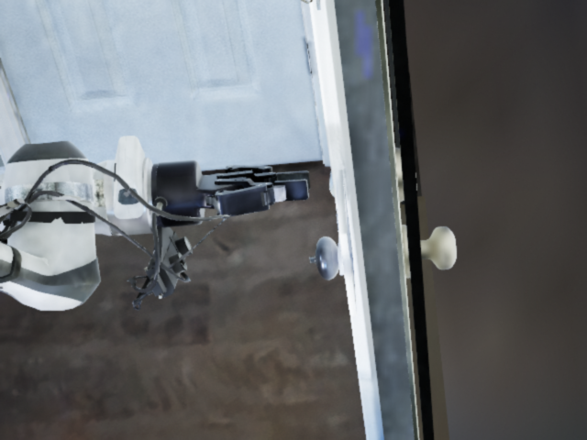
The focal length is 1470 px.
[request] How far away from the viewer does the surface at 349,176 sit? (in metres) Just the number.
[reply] 1.47
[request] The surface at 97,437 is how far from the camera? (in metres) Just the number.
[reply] 2.77
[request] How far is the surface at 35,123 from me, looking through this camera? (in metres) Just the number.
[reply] 3.05
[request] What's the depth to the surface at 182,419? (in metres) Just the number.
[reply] 2.77
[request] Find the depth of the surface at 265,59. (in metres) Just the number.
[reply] 2.93
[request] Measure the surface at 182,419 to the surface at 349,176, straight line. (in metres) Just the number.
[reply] 1.40
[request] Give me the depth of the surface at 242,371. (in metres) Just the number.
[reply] 2.83
